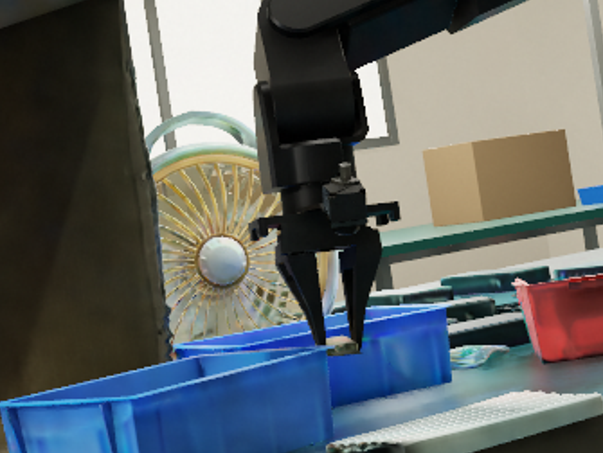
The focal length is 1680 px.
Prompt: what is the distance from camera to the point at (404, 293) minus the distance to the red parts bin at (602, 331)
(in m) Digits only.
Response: 0.7

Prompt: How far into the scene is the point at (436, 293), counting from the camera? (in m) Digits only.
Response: 2.1

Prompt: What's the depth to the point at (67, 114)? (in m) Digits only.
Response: 1.4

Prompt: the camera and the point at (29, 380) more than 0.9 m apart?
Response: Yes

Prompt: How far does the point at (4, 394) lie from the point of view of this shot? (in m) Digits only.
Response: 1.5

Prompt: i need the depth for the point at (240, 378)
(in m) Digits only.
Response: 1.1

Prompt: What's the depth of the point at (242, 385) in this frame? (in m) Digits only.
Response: 1.1

